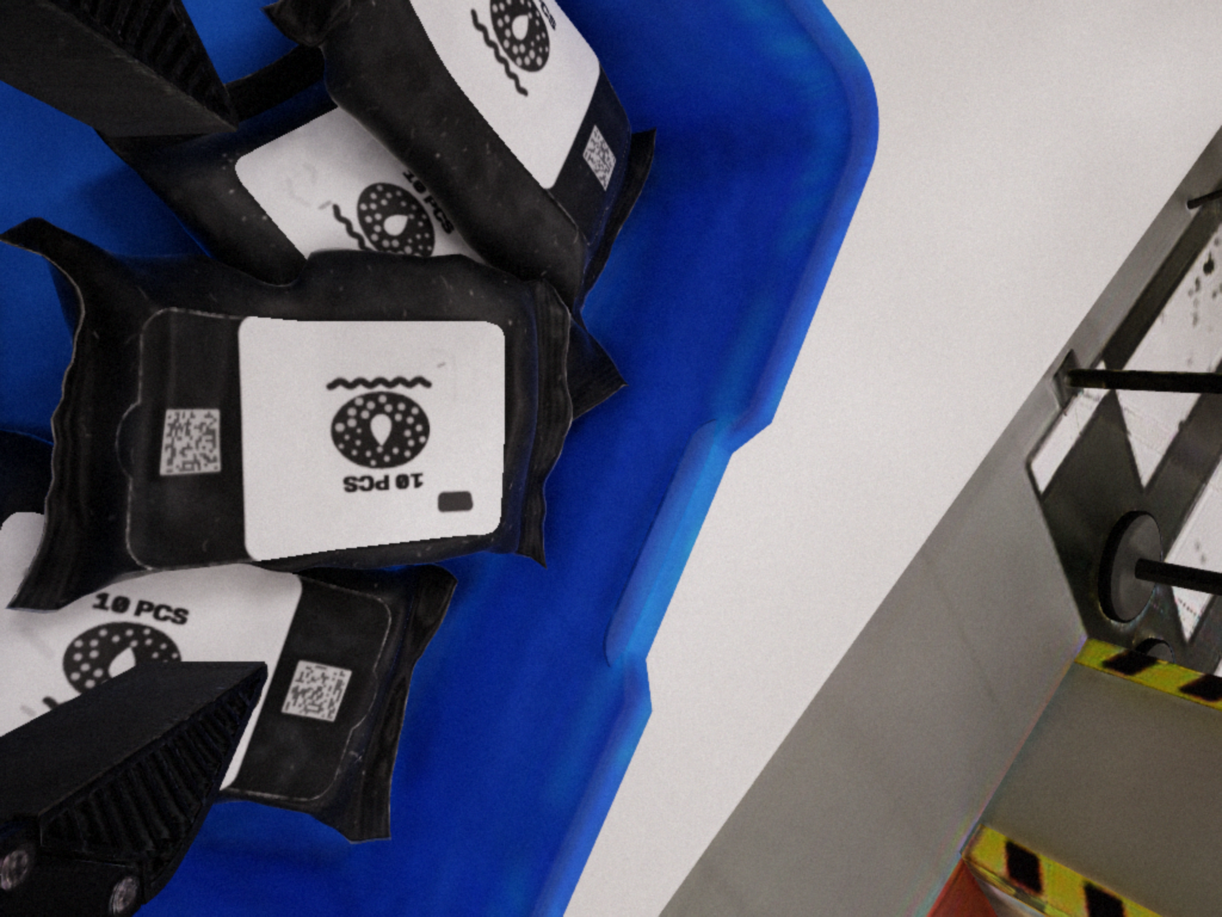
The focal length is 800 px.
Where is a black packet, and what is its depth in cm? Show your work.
Location: (412, 404)
Edges: (52, 415), (572, 408)
Size in the image = sqrt((572 - 52)^2 + (415 - 408)^2) = 520 px
Actual size: about 12.4 cm
Distance = focal length * actual size / size in the image = 800 * 12.4 / 520 = 19.1 cm
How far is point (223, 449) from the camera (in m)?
0.176
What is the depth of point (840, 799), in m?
1.706
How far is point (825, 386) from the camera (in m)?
0.371
